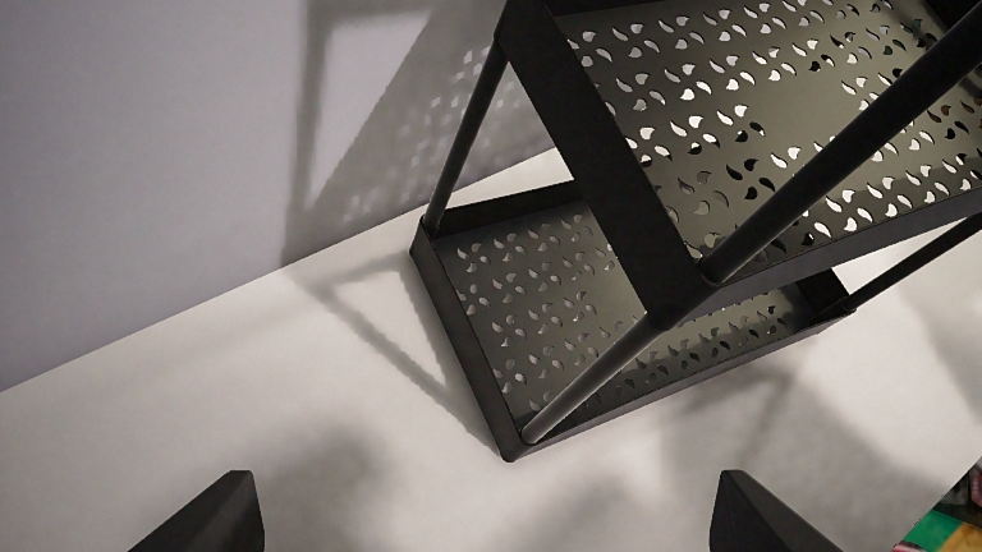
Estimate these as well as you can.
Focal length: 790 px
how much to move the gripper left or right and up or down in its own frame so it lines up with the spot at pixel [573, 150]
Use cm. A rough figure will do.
Right by 4 cm; down by 6 cm.
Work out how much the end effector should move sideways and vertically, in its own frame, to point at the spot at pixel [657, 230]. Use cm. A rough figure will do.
Right by 7 cm; down by 7 cm.
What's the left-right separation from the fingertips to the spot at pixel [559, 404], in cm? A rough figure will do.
Right by 4 cm.
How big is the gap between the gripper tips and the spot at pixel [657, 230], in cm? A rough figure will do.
Approximately 25 cm.
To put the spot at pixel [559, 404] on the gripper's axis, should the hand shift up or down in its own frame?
Down.
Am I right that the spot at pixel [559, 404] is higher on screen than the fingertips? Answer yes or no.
Yes.
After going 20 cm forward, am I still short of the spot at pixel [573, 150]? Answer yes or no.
Yes.
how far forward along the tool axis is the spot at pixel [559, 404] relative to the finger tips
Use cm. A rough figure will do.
Approximately 30 cm.
